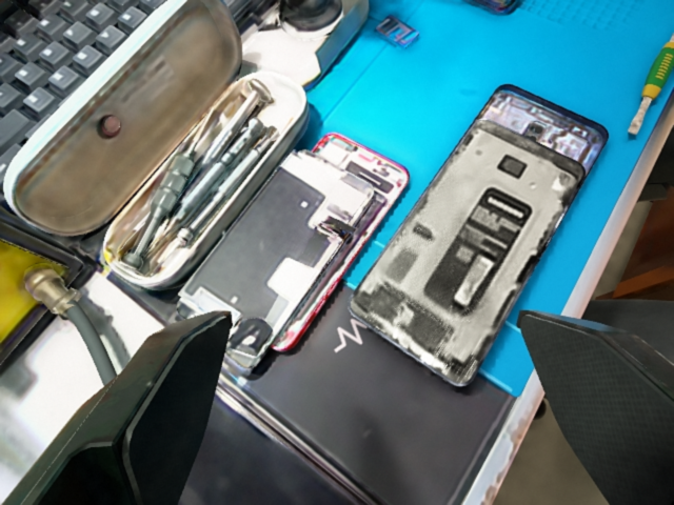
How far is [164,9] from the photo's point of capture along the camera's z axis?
18.7 centimetres

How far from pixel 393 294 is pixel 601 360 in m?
0.13

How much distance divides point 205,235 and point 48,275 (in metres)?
0.09

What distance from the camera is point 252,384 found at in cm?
20.4

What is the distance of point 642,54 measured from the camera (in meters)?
0.26

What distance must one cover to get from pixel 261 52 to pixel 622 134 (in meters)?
0.25

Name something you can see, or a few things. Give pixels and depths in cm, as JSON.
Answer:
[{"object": "disassembled phone chassis", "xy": [515, 216], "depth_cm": 21.4}, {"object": "grey screwdriver", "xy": [158, 211], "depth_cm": 21.6}, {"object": "dark grey cable", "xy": [91, 330], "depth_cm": 19.4}]

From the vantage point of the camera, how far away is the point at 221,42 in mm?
236

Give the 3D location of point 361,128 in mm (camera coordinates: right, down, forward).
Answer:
(17, -86, 254)

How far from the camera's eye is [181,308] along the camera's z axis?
0.21 m

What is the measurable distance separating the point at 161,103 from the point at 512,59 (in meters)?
0.24

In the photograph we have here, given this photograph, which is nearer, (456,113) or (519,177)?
(519,177)

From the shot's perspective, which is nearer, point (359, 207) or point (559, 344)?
point (559, 344)

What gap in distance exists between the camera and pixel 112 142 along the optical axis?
0.690ft

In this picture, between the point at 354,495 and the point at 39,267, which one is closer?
the point at 354,495

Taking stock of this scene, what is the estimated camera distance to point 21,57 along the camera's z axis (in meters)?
0.23

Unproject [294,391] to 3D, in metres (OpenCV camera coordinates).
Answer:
(-0.023, 0.077, 0.201)

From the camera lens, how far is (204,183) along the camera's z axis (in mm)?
226
